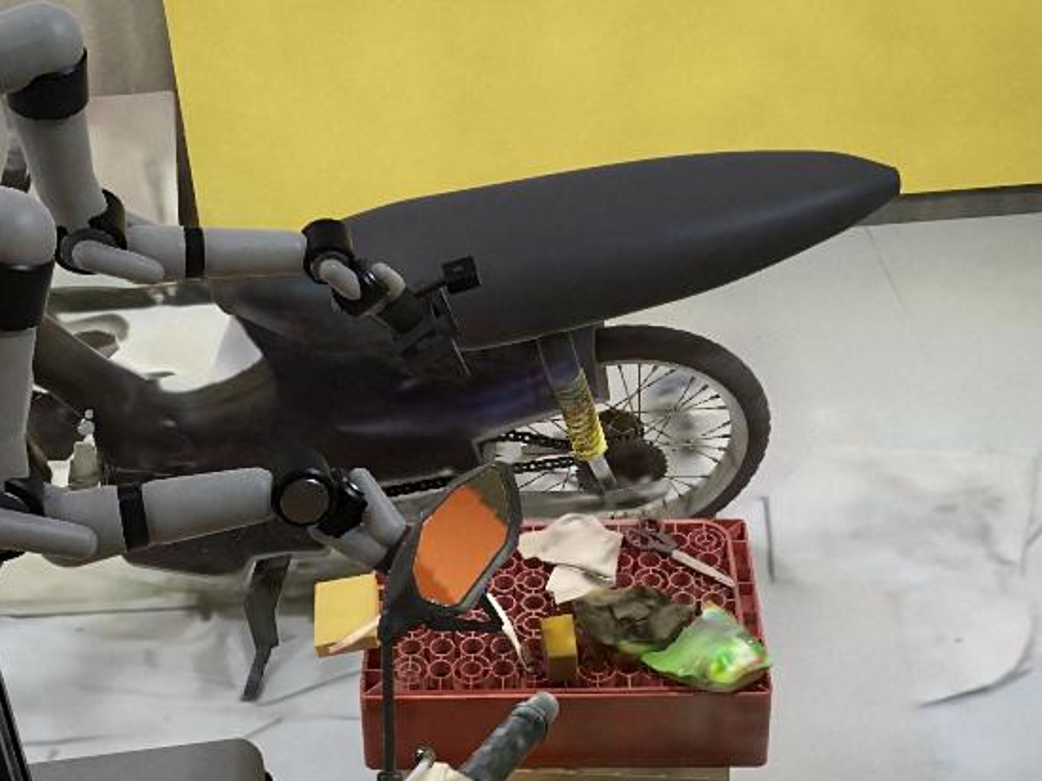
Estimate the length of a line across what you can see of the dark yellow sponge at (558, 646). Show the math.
Actual size ≈ 7.5 cm
Edges: (555, 616), (562, 681)
Size in the image = sqrt((562 - 555)^2 + (681 - 616)^2) = 65 px
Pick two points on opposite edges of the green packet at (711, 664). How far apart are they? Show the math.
Actual size ≈ 9.4 cm
Edges: (684, 629), (732, 691)
Size in the image = sqrt((732 - 684)^2 + (691 - 629)^2) = 78 px
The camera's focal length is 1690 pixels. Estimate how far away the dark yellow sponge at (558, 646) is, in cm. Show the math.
Depth = focal length * actual size / size in the image = 1690 * 7.5 / 65 = 195.0 cm
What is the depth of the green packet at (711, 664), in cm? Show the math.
Depth = focal length * actual size / size in the image = 1690 * 9.4 / 78 = 203.7 cm
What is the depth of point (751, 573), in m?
2.052
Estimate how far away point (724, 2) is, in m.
3.560
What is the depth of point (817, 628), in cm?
285.8
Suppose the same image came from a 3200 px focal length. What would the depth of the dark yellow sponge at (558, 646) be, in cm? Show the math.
Depth = focal length * actual size / size in the image = 3200 * 7.5 / 65 = 369.2 cm
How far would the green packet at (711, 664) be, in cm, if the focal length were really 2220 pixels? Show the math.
Depth = focal length * actual size / size in the image = 2220 * 9.4 / 78 = 267.5 cm
